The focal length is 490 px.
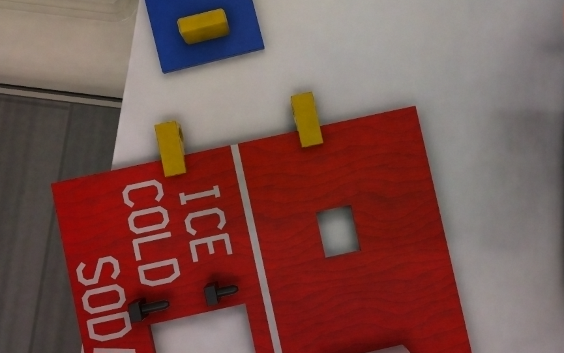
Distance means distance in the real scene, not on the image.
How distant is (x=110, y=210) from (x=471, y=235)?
20.1cm

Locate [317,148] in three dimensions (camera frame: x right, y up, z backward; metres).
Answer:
(0.019, 0.015, -0.268)

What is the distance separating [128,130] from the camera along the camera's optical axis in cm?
28.0

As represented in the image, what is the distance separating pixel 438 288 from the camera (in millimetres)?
265

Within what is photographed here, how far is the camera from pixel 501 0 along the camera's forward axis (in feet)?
0.93

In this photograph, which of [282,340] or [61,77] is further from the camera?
[61,77]

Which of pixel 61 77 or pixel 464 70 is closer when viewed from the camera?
pixel 464 70

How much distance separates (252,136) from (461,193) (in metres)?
0.12

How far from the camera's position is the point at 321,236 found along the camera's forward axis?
275mm

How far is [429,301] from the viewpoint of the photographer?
264mm

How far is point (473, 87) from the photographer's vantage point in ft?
0.92

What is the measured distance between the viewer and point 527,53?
282mm

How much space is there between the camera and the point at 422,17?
0.28 m

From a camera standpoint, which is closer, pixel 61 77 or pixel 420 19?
pixel 420 19

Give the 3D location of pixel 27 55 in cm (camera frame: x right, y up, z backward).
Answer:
(-37.6, 17.8, -72.3)

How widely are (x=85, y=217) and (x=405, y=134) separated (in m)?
0.18

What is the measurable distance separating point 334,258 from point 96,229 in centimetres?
13.0
